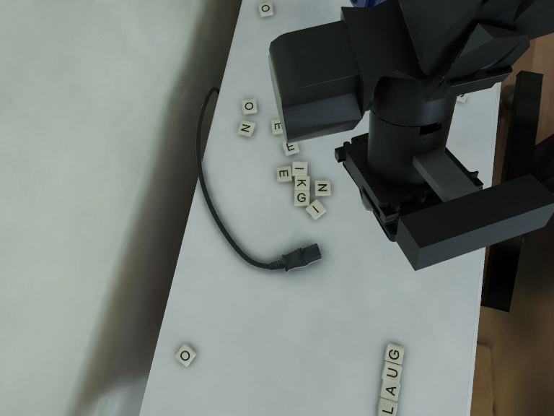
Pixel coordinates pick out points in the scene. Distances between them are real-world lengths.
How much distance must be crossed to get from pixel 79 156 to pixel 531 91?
109.3 cm

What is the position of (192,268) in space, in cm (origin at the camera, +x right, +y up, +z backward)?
(-10.3, -7.4, -47.4)

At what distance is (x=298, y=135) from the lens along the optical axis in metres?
0.243

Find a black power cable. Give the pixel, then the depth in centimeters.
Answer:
[296, 258], 44.7 centimeters

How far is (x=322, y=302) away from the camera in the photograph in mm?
453

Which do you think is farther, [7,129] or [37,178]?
[37,178]

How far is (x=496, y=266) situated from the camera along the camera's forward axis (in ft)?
3.020

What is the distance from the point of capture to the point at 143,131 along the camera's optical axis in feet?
1.612

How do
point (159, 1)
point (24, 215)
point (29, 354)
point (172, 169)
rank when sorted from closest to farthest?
1. point (24, 215)
2. point (29, 354)
3. point (159, 1)
4. point (172, 169)

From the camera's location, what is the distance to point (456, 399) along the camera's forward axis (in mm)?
421

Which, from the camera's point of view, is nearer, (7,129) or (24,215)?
(7,129)

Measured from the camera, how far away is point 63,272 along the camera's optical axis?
1.315 feet

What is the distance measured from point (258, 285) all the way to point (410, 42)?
1.073ft

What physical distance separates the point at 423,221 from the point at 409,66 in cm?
9.0

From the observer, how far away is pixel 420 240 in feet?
0.739

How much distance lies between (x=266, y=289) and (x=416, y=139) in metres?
0.269

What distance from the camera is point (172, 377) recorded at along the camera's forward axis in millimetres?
449

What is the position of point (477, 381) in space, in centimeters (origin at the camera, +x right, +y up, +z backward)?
(50.6, -43.7, -97.3)

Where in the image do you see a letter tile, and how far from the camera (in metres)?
[391, 389], 0.423 metres
